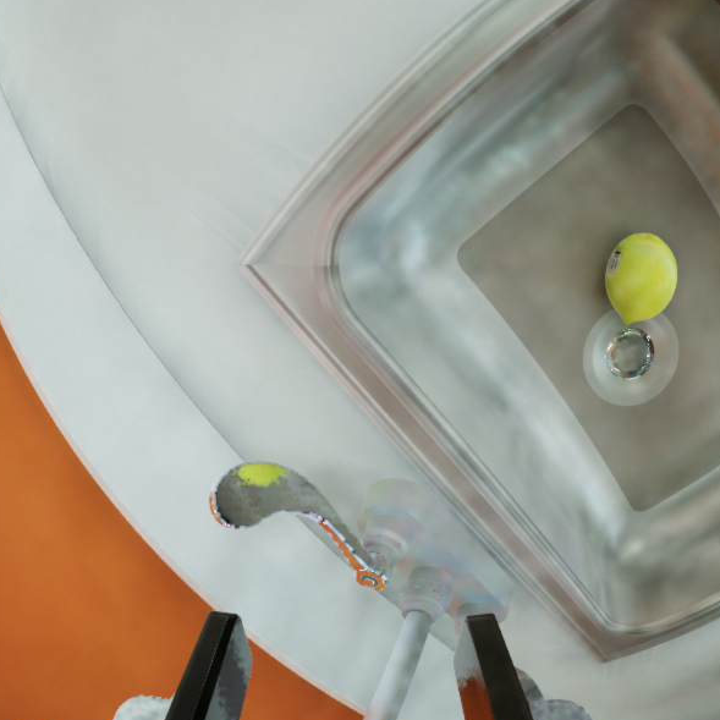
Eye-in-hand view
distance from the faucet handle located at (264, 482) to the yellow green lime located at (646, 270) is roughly 25cm
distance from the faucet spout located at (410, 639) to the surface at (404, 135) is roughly 27cm
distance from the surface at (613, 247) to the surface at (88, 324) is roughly 41cm
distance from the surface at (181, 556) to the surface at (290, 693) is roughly 13cm
